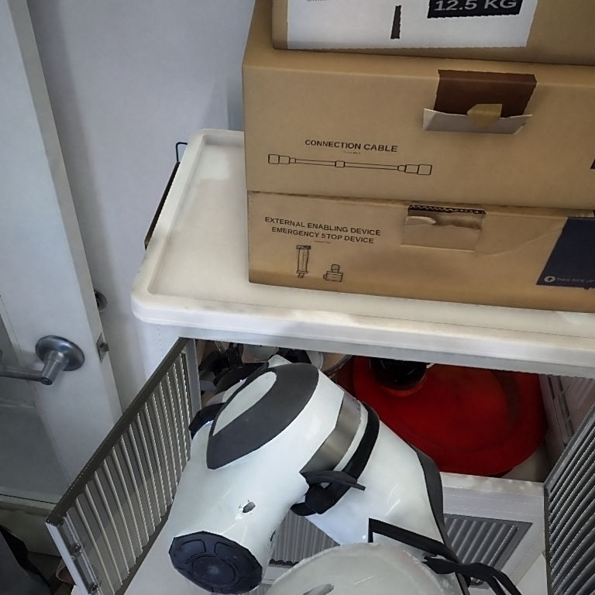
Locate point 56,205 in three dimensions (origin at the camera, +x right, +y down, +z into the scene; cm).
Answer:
(-36.2, -13.8, 97.0)

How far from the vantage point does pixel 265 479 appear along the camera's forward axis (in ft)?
1.50

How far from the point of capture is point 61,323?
1.16 m

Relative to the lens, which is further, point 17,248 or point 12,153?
point 17,248

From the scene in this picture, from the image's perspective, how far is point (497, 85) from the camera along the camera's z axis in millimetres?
426

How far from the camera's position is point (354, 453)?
468 millimetres

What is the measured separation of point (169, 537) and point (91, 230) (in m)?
0.82

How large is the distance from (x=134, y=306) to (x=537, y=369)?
35.1cm

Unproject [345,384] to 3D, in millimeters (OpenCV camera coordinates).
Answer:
(61, 112, 827)

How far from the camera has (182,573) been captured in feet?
1.56

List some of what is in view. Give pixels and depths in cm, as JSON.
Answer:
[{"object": "red plate", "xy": [508, 376], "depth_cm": 85.3}, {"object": "brown cardboard box", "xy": [430, 146], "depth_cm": 46.4}]

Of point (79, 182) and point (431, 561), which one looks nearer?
point (431, 561)

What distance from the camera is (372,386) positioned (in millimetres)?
821

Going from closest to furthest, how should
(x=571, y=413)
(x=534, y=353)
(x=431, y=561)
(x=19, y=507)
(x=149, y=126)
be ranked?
(x=431, y=561) → (x=534, y=353) → (x=571, y=413) → (x=149, y=126) → (x=19, y=507)

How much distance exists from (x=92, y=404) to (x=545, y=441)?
0.90m

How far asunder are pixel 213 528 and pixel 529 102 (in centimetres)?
36.3

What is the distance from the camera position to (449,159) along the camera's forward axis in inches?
18.54

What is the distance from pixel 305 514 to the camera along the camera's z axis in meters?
0.48
